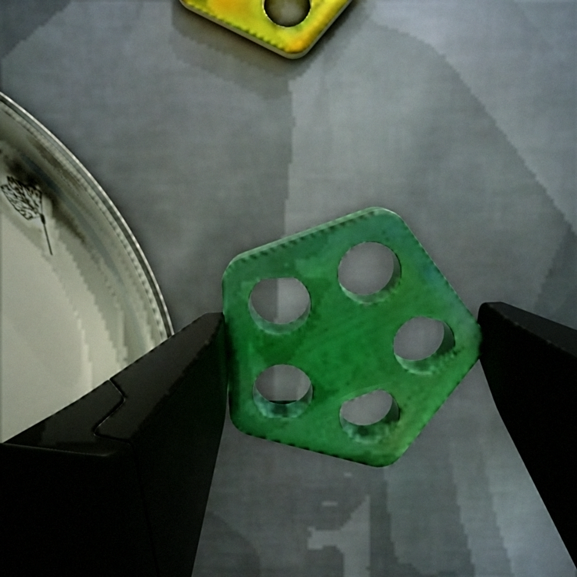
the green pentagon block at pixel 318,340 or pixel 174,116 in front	The green pentagon block at pixel 318,340
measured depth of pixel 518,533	17.7 centimetres
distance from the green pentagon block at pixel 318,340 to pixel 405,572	11.7 centimetres
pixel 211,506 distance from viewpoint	17.4 centimetres
